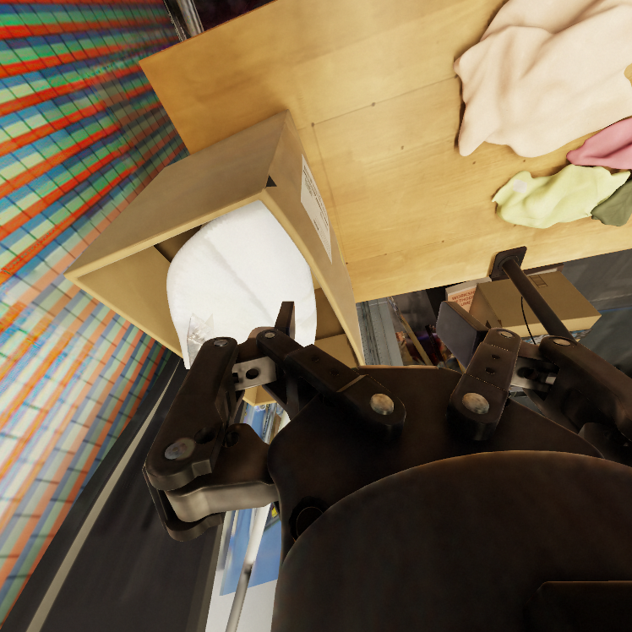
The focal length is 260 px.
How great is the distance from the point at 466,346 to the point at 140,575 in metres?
0.670

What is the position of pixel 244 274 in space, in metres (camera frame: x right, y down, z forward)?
(-0.086, -0.050, 0.318)

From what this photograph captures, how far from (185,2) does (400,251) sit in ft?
3.271

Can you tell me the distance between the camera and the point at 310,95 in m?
0.417

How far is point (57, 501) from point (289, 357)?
1.927 feet

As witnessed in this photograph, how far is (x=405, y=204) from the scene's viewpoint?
553 mm

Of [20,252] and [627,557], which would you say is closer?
[627,557]

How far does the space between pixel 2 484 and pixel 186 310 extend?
34.8 centimetres

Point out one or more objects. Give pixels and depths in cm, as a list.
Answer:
- yellow-green cloth [562,201]: 50.5 cm

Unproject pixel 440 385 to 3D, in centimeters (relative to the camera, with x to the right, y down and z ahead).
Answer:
(4.1, 2.3, 8.6)

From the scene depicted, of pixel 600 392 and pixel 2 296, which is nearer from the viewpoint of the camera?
pixel 600 392

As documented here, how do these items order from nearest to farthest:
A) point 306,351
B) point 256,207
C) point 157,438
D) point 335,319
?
point 157,438 → point 306,351 → point 256,207 → point 335,319

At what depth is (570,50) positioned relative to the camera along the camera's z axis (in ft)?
1.079

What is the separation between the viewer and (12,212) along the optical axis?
0.411m

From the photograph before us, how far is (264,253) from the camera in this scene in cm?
30.1

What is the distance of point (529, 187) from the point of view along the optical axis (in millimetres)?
500

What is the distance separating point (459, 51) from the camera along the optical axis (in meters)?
0.379

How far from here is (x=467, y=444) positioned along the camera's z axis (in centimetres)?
6.6
